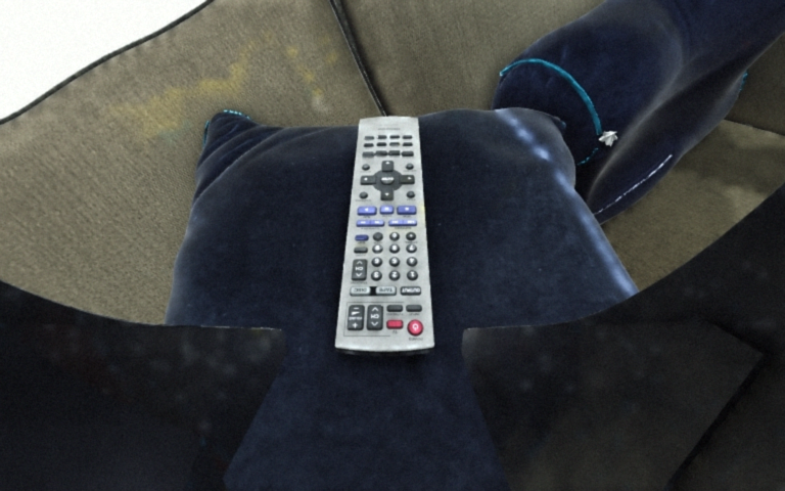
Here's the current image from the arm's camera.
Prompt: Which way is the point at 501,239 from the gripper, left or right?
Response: right

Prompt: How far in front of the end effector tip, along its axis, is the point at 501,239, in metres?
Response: 0.072 metres

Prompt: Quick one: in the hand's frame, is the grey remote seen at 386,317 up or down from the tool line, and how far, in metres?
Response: down by 0.010 metres

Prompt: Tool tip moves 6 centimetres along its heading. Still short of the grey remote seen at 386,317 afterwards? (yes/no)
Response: no

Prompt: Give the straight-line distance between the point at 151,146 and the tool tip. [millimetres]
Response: 359 millimetres

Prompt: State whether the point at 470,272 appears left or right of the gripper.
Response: right

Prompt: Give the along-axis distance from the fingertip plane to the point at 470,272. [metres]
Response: 0.056 metres

